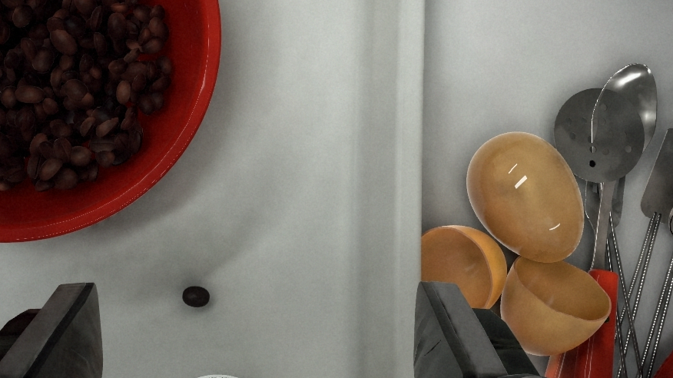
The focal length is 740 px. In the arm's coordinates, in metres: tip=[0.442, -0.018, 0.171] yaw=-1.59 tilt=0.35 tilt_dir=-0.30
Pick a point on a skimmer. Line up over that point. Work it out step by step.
Skimmer: at (575, 109)
Where the gripper would land: (232, 268)
Error right in the picture: about 0.169 m
Error up in the picture: about 0.077 m
Picture right, in the arm's axes = (cos(yaw), sin(yaw)) = (cos(-1.59), sin(-1.59)) = (-0.019, -1.000)
Picture up, in the arm's axes = (-sin(yaw), cos(yaw)) = (1.000, -0.019)
Move = error right * picture right + error up * picture up = 0.169 * (-0.019, -1.000) + 0.077 * (1.000, -0.019) = (0.074, -0.170) m
Target = tip + move = (0.442, -0.018) + (0.074, -0.170) = (0.516, -0.188) m
Distance to move = sqrt(0.074^2 + (-0.170)^2) = 0.185 m
Lined up to begin with (within 0.02 m)? 0.185 >= 0.02, so no
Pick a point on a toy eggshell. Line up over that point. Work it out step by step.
Toy eggshell: at (523, 192)
Where the gripper would land: (232, 268)
Error right in the picture: about 0.125 m
Error up in the picture: about 0.034 m
Picture right, in the arm's axes = (cos(yaw), sin(yaw)) = (cos(-1.59), sin(-1.59)) = (-0.019, -1.000)
Picture up, in the arm's axes = (-sin(yaw), cos(yaw)) = (1.000, -0.019)
Move = error right * picture right + error up * picture up = 0.125 * (-0.019, -1.000) + 0.034 * (1.000, -0.019) = (0.032, -0.126) m
Target = tip + move = (0.442, -0.018) + (0.032, -0.126) = (0.474, -0.144) m
Distance to move = sqrt(0.032^2 + (-0.126)^2) = 0.130 m
Lined up to begin with (within 0.02 m)? 0.130 >= 0.02, so no
